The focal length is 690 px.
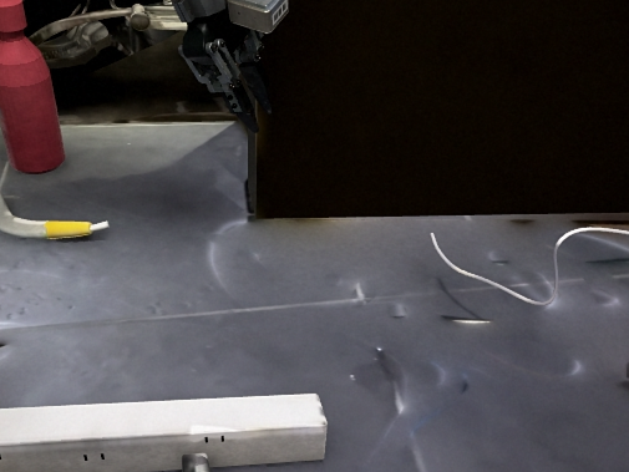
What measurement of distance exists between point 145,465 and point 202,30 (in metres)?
0.38

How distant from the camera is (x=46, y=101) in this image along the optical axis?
0.88 m

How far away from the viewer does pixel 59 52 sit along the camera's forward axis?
1.17 metres

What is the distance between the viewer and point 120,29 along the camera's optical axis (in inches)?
48.74

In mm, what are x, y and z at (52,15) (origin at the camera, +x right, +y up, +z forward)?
(-447, 379, 1222)

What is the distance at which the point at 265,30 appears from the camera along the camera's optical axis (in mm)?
610

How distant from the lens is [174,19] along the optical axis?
1126 mm

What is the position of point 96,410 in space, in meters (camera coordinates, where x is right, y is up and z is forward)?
(-0.173, -0.139, 0.572)

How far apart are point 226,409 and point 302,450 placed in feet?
0.24

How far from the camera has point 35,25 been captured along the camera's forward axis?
1.23 metres

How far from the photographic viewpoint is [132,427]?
0.56 m

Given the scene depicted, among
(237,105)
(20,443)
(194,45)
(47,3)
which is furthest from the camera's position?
(47,3)

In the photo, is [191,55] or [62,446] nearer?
[62,446]

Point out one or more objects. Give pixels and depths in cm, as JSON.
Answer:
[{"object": "white power strip", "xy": [217, 434], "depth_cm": 56.3}, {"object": "red bottle", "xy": [21, 136], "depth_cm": 88.2}]

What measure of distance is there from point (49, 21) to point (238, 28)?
0.69m

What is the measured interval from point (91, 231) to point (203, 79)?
25.1 cm

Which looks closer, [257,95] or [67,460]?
[67,460]

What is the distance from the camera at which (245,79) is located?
2.361 feet
